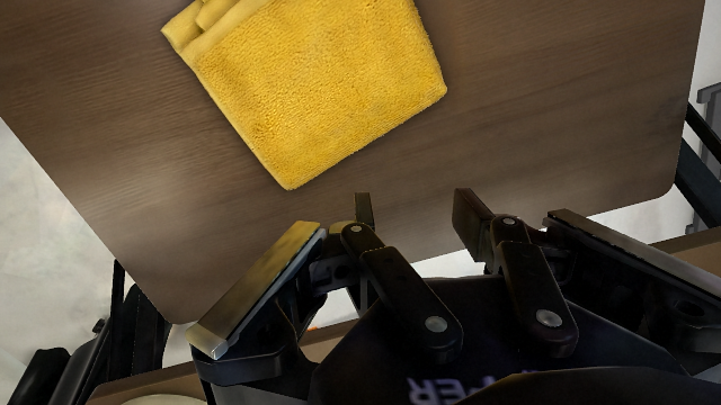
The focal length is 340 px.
Query: How far from the camera would you say the spot at pixel (x=331, y=219) is? Measure in mm.
Result: 374 mm.
Query: How far from the camera would you say the spot at pixel (x=213, y=314) is? Measure in mm.
Result: 80 mm.
Query: How far from the camera would you say the spot at pixel (x=303, y=315) is? Measure in mm.
Result: 117 mm.
Query: How far from the camera would you say the spot at pixel (x=613, y=331) is? Measure in mm.
Result: 80 mm.
Query: How far from the camera would you say the spot at pixel (x=32, y=48) is? Measure in mm.
Result: 280 mm.
